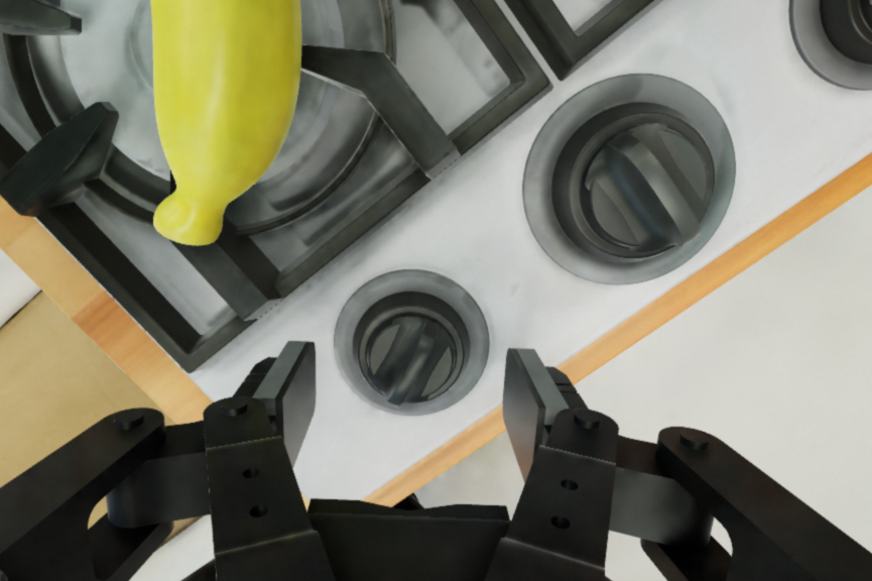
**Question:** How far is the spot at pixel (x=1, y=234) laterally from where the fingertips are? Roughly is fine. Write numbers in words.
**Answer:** Left fourteen centimetres

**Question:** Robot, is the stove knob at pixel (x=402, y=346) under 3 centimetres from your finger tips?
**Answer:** Yes

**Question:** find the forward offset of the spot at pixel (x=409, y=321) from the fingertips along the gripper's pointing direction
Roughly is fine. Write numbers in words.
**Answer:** One centimetre

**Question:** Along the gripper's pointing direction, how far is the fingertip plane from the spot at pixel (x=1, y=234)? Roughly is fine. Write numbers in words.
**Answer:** Four centimetres

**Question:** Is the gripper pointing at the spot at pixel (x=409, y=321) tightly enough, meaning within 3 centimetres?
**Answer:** Yes

